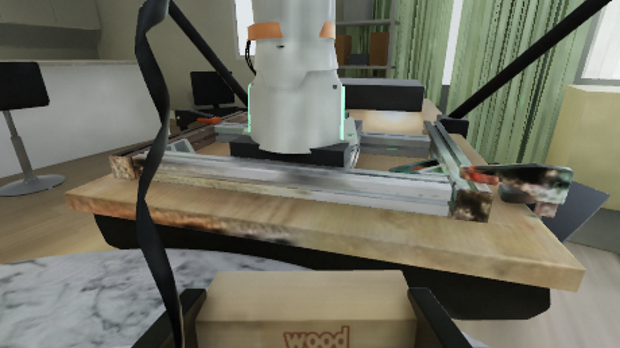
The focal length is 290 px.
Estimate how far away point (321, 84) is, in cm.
37.9
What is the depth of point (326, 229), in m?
0.32
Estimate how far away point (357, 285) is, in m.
0.11
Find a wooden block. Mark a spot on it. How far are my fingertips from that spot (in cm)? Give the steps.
Where the fingertips would meet: pixel (309, 303), depth ≈ 11.0 cm
Wooden block: pixel (371, 306), depth ≈ 9.6 cm
Forward = object depth − fingertip depth = 9.6 − 11.0 = -1.4 cm
Right of the fingertips ≈ 2.2 cm
Down from the fingertips ≈ -0.6 cm
Straight-line distance = √(forward² + right² + down²) = √((-1.4)² + 2.2² + (-0.6)²) = 2.7 cm
